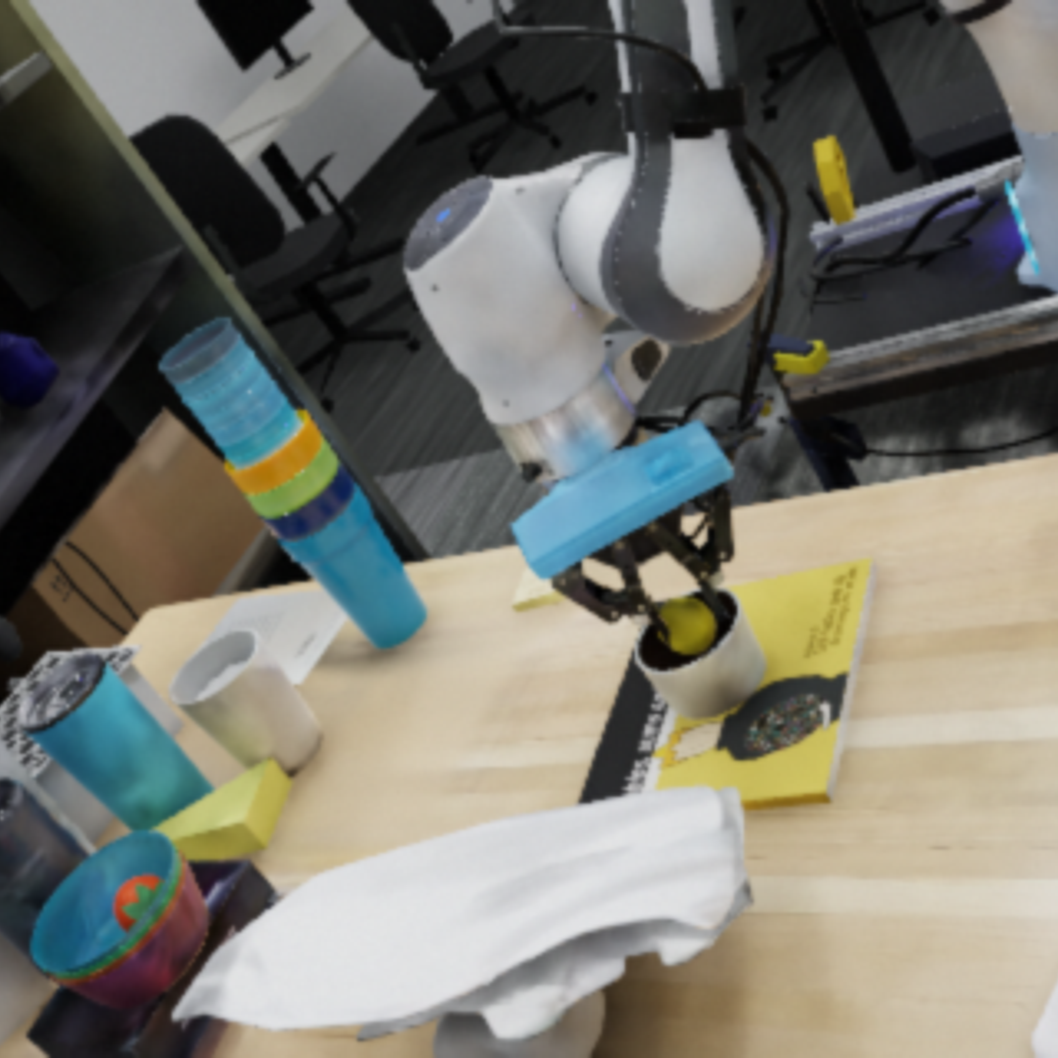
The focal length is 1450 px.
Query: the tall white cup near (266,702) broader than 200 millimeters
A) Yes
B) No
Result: B)
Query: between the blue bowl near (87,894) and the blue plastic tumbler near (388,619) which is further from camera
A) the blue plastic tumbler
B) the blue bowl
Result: A)
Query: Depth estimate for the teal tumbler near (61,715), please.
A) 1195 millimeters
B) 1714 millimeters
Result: A)
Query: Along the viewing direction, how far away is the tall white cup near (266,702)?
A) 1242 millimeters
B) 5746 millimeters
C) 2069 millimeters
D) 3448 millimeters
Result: A)
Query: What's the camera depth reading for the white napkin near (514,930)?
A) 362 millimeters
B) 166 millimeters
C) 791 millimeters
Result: C)
